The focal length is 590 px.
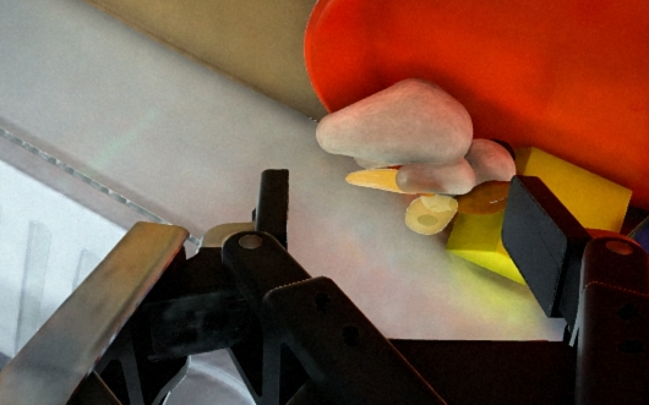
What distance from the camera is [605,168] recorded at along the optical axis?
0.674 feet

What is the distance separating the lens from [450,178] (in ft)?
0.615

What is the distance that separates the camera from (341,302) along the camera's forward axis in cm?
9.6

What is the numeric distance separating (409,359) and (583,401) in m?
0.026

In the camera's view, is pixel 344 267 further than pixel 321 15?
Yes

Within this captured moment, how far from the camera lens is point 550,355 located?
9.7cm

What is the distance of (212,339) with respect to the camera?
120 millimetres

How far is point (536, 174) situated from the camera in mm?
206

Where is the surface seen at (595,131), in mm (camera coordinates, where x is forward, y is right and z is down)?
(184, 84, -22)

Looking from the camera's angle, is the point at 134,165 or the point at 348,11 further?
the point at 134,165

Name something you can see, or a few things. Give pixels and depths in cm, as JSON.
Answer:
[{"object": "plush toy", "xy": [377, 124], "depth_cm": 18.6}]

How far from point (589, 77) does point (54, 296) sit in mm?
184

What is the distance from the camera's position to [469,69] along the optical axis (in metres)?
0.178

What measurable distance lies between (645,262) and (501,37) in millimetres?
70

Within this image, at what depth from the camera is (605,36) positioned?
14.1cm

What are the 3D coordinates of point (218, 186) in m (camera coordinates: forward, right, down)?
(0.201, -0.036, -0.006)

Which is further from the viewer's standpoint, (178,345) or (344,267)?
(344,267)

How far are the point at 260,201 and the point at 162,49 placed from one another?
0.421 ft
